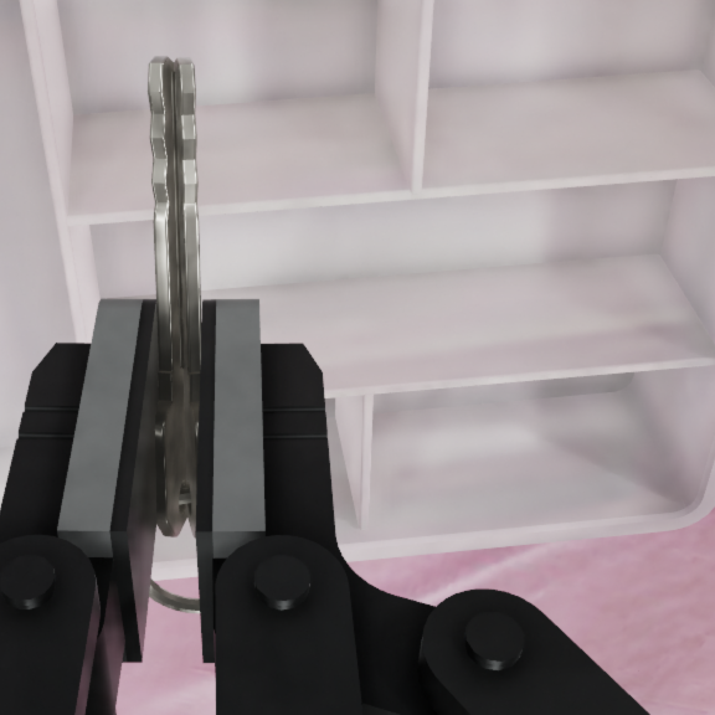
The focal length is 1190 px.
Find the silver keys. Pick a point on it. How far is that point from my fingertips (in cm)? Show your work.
Where the fingertips would meet: pixel (181, 394), depth ≈ 14.2 cm
Silver keys: pixel (175, 286), depth ≈ 14.0 cm
Forward = object depth - fingertip depth = 14.0 - 14.2 = -0.2 cm
Right of the fingertips ≈ -0.1 cm
Down from the fingertips ≈ -1.3 cm
Distance = √(forward² + right² + down²) = √((-0.2)² + (-0.1)² + (-1.3)²) = 1.3 cm
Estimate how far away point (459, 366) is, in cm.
22.6
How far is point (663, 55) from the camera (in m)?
0.224
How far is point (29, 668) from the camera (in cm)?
10.0
